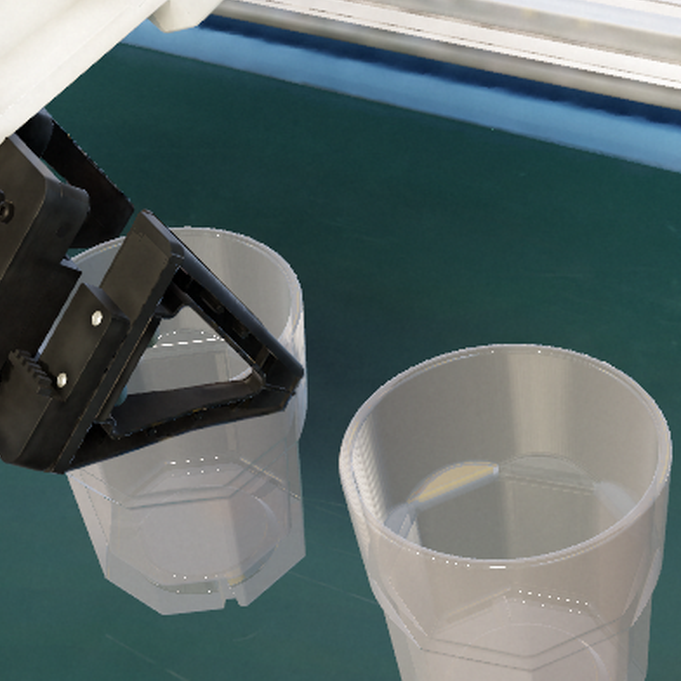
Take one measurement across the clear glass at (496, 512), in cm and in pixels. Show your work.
True span ~ 7.8 cm
Edges: (349, 512), (666, 512)
Span in pixels = 666 - 349 = 317 px
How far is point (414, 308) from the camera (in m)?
0.73
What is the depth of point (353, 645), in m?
0.61
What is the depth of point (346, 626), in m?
0.61
